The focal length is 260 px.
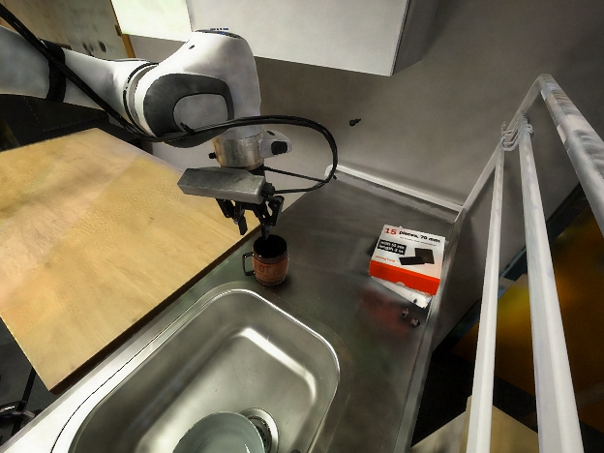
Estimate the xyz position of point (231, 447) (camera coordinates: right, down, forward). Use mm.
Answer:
(-146, 455, 553)

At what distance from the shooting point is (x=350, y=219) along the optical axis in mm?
905

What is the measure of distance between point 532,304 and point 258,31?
0.761 meters

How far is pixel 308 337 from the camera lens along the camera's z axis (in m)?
0.610

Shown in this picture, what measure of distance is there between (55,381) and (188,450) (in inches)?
11.10

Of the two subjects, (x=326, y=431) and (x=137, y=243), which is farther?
(x=137, y=243)

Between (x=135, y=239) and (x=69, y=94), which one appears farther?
(x=135, y=239)

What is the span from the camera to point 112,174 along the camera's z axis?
102.4 centimetres

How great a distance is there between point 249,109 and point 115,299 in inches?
22.21

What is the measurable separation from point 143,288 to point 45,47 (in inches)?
20.65

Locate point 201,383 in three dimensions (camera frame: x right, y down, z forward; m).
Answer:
(-0.242, 0.376, 0.634)

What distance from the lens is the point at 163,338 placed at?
560mm

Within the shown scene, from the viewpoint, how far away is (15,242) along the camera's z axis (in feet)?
2.399

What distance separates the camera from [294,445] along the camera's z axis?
1.835 feet

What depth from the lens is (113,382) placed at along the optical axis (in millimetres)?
494

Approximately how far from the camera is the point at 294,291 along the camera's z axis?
2.195 ft

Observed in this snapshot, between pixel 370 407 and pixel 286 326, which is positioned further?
pixel 286 326
